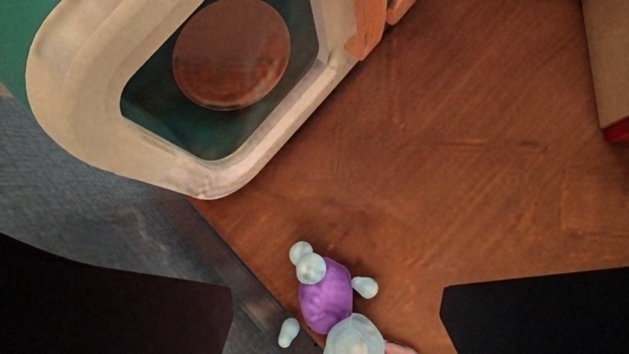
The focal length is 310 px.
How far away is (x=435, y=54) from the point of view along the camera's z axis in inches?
8.59

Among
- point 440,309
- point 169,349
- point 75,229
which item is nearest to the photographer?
point 169,349

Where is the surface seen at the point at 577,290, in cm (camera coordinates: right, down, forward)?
(4.2, 1.8, 4.9)

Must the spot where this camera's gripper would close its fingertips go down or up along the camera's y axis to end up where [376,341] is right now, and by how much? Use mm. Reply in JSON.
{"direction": "down", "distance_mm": 49}

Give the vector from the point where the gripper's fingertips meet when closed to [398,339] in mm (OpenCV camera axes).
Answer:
(44, 59, 89)

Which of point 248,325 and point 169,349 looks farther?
point 248,325

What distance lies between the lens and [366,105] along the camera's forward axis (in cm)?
21.9

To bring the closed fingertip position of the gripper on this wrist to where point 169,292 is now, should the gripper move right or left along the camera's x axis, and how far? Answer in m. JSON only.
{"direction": "left", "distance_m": 0.034}

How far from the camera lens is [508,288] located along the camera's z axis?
0.065 m

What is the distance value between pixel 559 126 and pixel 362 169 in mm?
126

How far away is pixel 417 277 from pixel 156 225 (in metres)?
0.235

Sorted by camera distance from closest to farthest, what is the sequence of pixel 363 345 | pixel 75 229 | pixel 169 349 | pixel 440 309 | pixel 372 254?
pixel 169 349, pixel 440 309, pixel 363 345, pixel 372 254, pixel 75 229

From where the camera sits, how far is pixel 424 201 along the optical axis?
0.200m

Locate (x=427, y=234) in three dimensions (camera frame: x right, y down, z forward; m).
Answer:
(0.072, 0.036, 0.195)

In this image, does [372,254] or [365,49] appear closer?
[365,49]

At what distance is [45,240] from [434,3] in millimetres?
322

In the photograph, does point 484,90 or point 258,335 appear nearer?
point 484,90

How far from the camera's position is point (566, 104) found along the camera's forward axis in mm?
197

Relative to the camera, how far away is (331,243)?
0.204m

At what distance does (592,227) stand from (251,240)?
0.690 feet

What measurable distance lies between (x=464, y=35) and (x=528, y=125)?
0.076 m

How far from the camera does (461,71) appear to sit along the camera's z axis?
21.3cm

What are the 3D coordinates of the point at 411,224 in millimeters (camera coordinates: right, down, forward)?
(63, 31, 198)

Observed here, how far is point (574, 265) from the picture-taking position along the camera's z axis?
0.587 ft

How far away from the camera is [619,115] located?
17.6 centimetres

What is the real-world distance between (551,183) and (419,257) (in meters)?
0.092

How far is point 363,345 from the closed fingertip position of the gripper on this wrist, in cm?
6.3
